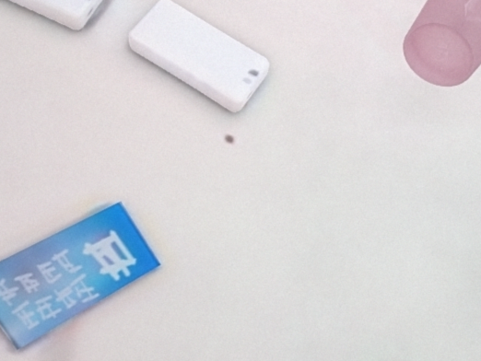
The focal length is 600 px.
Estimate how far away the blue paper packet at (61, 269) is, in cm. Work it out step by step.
True size: about 7.9 cm
Endpoints: (43, 239), (85, 309)
Size in the image = sqrt((85 - 43)^2 + (309 - 239)^2) = 82 px
Depth = focal length * true size / size in the image = 600 * 7.9 / 82 = 57.8 cm
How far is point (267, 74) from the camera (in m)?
0.708
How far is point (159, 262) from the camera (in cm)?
59.4
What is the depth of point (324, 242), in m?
0.631
